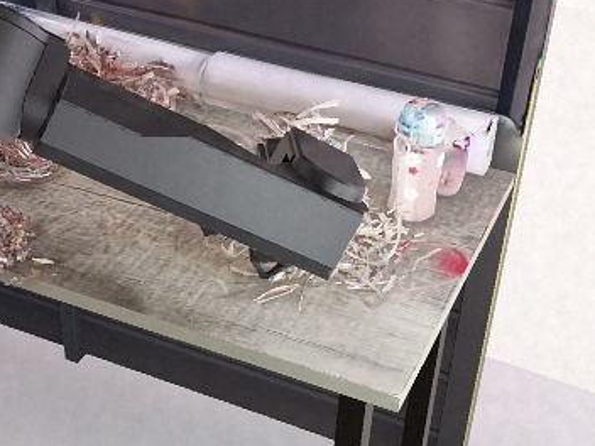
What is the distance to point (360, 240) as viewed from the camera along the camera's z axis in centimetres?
164.6

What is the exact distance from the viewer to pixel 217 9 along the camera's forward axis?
6.568ft

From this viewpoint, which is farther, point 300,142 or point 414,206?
point 414,206

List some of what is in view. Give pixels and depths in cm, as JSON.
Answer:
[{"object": "drinking bottle", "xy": [418, 190], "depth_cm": 173.3}]

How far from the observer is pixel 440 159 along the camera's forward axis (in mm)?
1717

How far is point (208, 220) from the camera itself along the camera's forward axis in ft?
3.676

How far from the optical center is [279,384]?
2.410 metres

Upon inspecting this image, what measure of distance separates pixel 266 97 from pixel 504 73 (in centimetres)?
40.0

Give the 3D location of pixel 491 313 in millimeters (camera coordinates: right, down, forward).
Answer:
(349, 164, 2079)

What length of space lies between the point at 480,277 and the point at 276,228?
98.1 centimetres

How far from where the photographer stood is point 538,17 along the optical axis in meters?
1.760

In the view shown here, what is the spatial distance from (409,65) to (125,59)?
50.7cm

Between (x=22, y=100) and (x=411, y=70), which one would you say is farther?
(x=411, y=70)

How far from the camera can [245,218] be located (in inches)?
44.05

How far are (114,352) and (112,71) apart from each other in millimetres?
804

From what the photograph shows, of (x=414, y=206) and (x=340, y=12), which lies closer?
(x=414, y=206)

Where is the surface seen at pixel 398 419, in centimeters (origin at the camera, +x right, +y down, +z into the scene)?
(20.5, 40.1, 233.1)

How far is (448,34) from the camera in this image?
1.857 meters
